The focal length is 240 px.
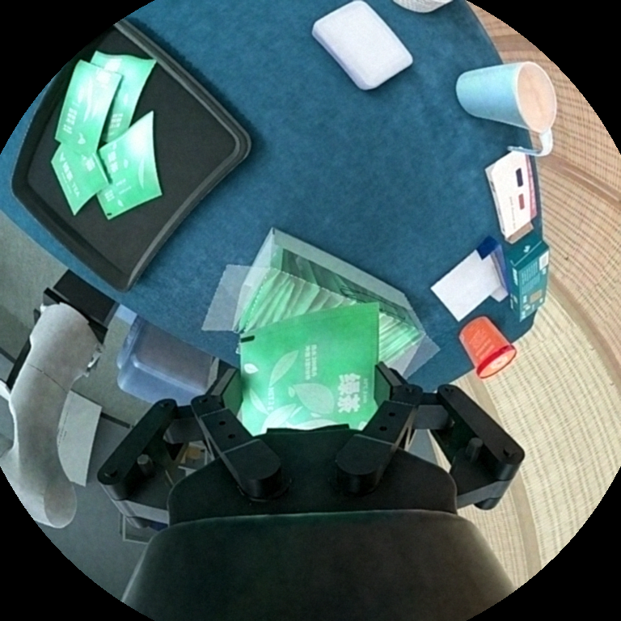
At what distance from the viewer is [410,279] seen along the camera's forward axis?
0.36 m

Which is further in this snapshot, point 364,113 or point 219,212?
point 219,212

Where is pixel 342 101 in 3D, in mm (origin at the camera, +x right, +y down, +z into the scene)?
(33, -217, 180)

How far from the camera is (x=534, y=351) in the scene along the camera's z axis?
63.9 centimetres

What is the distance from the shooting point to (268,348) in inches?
5.39

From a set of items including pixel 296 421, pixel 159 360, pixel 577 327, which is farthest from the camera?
pixel 577 327

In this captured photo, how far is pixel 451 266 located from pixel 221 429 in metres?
0.40

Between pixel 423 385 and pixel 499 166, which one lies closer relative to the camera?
pixel 499 166

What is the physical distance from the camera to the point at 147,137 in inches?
6.56

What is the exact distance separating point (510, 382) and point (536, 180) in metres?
0.76

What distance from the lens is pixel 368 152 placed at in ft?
0.73

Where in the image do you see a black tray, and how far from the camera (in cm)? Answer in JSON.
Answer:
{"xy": [125, 246], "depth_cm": 25.5}

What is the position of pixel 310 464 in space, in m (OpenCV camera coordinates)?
(0.000, 0.046, 0.061)

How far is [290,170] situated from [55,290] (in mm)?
491

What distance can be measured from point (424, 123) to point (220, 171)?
0.24m

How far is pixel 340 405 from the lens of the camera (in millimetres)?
138

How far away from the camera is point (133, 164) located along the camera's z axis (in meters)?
0.18

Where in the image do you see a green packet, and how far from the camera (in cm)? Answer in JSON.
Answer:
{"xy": [137, 166], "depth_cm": 18.5}

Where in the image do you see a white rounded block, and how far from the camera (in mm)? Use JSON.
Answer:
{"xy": [373, 60], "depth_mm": 128}

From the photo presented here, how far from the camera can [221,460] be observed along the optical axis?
0.06 m

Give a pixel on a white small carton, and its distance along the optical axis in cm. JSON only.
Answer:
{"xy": [511, 195], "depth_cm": 23.9}
